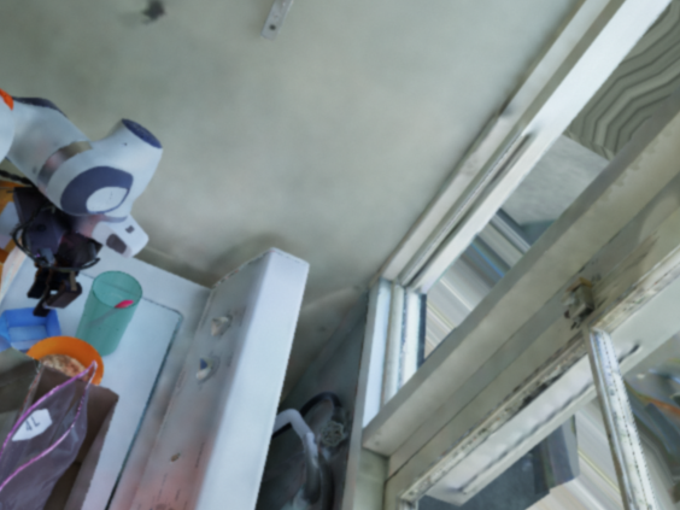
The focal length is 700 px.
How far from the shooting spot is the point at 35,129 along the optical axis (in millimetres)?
951

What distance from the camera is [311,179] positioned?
4.224ft

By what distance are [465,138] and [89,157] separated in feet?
1.987

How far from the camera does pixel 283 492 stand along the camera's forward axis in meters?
1.398

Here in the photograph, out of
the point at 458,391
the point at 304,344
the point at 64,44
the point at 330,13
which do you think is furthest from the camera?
the point at 304,344

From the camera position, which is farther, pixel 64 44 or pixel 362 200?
pixel 362 200

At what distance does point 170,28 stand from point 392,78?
1.196ft

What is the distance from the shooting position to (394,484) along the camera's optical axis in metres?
1.046

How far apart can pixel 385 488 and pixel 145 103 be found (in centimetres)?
75.7

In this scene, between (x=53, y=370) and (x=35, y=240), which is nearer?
(x=53, y=370)

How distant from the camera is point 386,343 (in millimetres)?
1283

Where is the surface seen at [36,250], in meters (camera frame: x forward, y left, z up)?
(0.992, 0.420, 0.007)

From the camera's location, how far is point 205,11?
3.598 ft

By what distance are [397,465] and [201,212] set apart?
61.6 centimetres

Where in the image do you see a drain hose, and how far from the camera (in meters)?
(295, 415), 1.277 meters

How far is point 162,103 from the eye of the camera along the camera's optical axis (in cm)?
121.9

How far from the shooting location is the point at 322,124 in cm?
120.7

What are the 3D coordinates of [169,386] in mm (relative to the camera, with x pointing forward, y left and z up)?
(1231, 294, -227)

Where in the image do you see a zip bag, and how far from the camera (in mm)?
(11, 484), 817 mm
